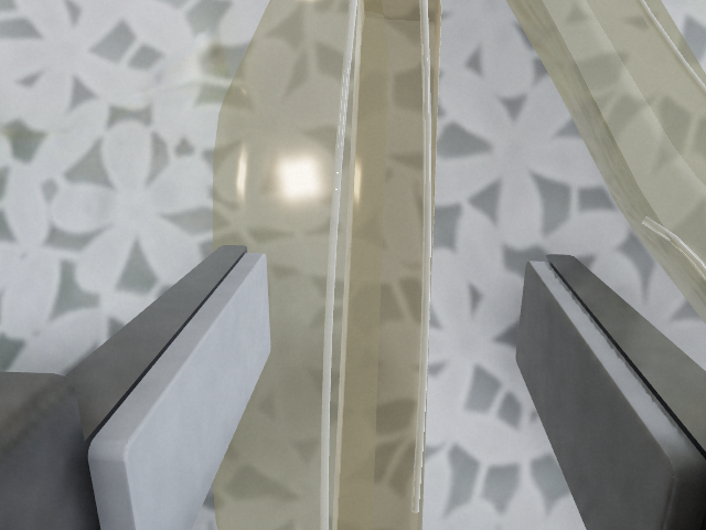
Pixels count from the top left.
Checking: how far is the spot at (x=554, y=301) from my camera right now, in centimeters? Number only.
7.0

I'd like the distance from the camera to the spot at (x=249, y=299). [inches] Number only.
3.1

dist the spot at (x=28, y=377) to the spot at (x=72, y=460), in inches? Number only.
0.3

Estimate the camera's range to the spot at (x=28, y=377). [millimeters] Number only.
40

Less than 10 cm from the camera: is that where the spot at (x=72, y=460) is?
yes

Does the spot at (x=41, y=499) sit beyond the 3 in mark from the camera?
no

